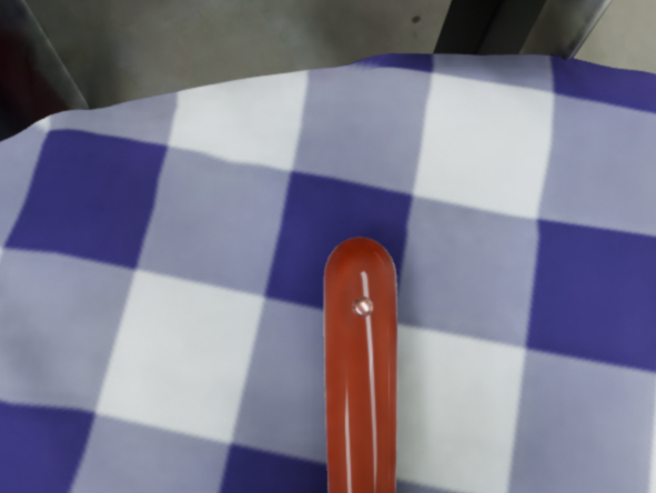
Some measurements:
Give the depth of the spot at column 320, row 322 relative to the camera. Report lengths in cm. Answer in JSON.
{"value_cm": 18.2}
I want to know how far the spot at column 557, row 243 is from the camera. Report lengths in cm. Answer in JSON.
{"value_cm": 18.9}
is the spot at column 541, row 320 nearer to camera compared to the spot at column 13, row 56
Answer in JSON.
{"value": true}
What's the camera depth reading for the spot at column 543, row 318, in cm? Answer in JSON.
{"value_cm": 18.4}
Work out how far the spot at column 386, row 40 is from the camera's viewpoint. Report lengths in cm. Answer in JSON.
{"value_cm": 102.6}
